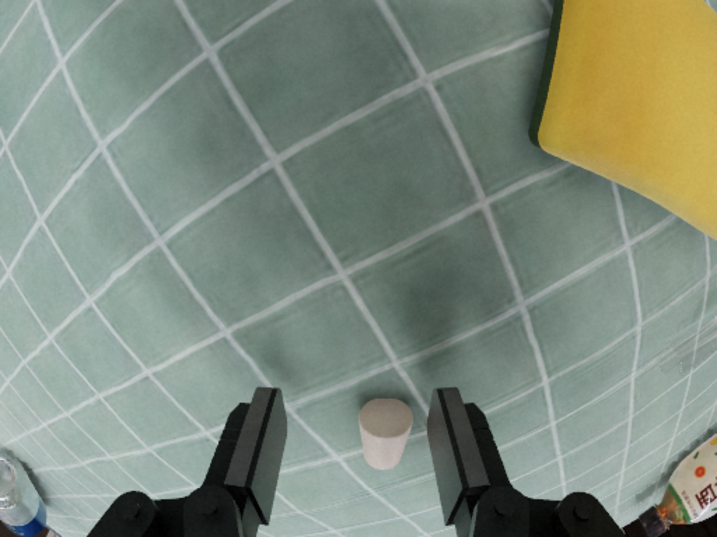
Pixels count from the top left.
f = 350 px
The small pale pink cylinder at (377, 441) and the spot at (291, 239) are 74 mm apart.
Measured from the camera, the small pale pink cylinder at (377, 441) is 110 mm away.
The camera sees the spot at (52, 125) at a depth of 83 mm.
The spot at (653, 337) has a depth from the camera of 113 mm.
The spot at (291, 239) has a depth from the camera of 102 mm.
